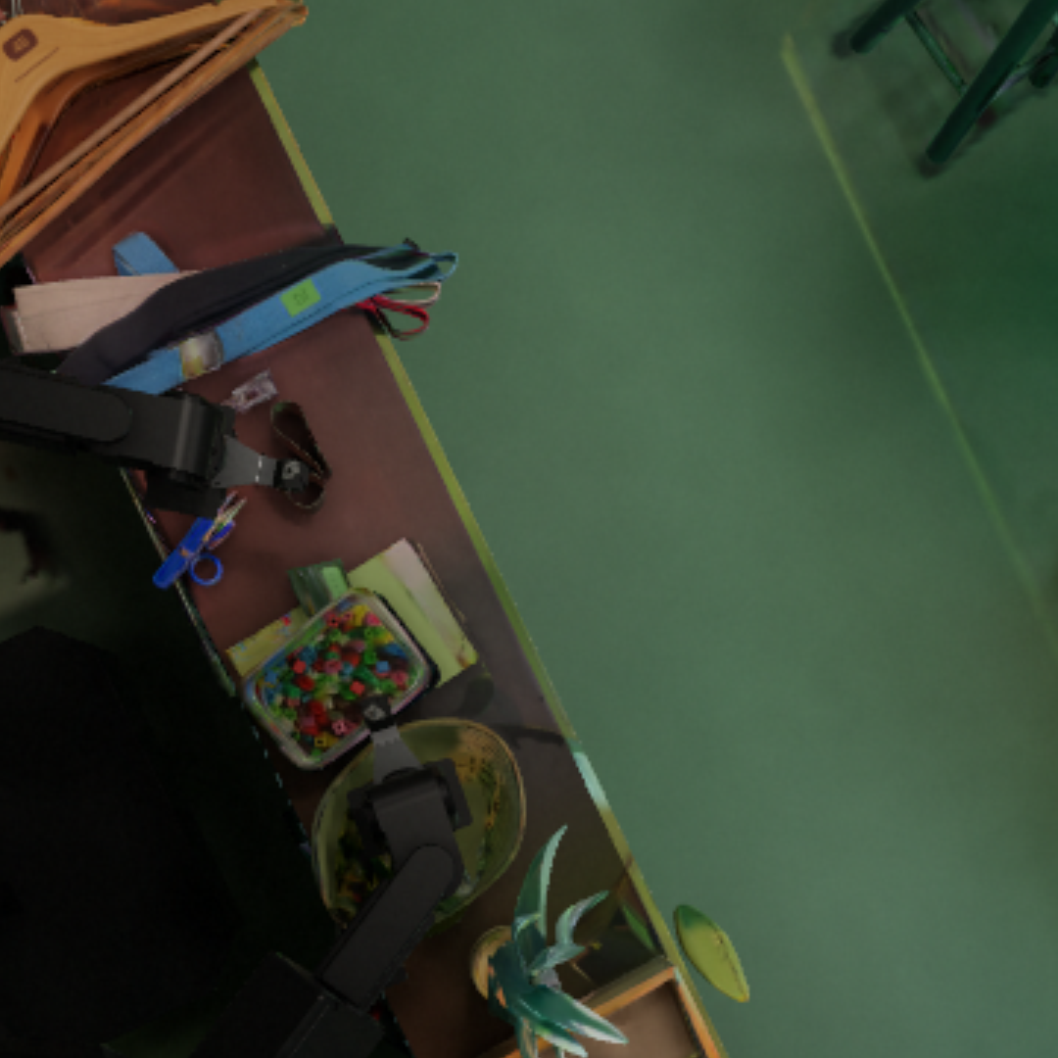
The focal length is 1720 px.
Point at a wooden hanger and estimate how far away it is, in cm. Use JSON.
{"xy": [27, 48], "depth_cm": 167.8}
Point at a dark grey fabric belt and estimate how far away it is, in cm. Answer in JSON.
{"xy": [204, 298], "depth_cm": 172.2}
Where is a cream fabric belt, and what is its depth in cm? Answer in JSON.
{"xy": [45, 312], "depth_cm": 172.5}
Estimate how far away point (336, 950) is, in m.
1.437
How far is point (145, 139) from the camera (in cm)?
174.0
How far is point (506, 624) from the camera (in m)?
1.791
